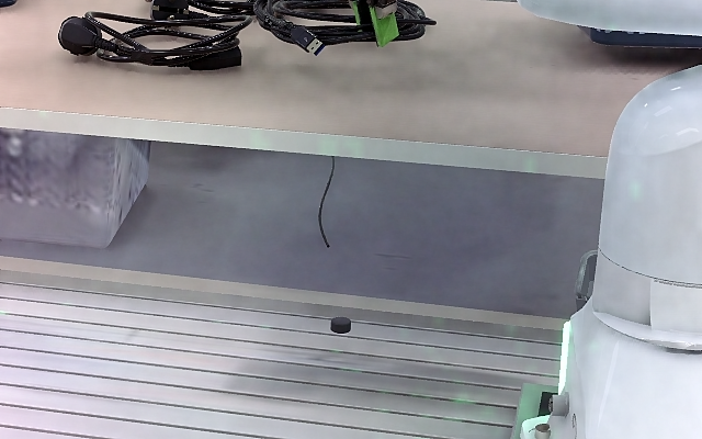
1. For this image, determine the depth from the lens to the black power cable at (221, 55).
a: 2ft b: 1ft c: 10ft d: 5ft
d
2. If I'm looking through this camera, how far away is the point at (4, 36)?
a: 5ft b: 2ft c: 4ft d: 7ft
a
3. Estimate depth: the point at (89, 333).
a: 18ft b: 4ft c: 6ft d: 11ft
b
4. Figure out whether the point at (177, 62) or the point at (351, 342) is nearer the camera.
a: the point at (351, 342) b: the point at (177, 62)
a
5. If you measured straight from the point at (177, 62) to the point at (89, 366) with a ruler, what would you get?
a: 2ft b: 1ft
b
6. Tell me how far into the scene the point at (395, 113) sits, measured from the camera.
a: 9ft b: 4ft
b
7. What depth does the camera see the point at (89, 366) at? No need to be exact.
4ft
